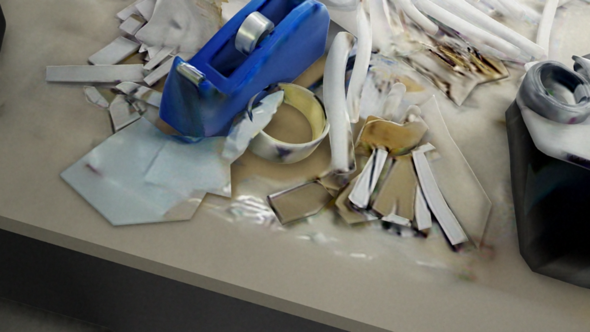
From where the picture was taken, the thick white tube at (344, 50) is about 65.1 centimetres away.
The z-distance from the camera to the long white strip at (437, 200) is 60.8 centimetres.
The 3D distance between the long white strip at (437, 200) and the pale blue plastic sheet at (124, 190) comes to 33.9 centimetres.
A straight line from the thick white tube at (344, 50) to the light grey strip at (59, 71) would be 33.3 centimetres long.
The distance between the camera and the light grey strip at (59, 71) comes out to 62.5 centimetres.
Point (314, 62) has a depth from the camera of 70.6 centimetres.
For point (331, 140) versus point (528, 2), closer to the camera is point (331, 140).
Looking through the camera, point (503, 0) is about 78.5 centimetres away.
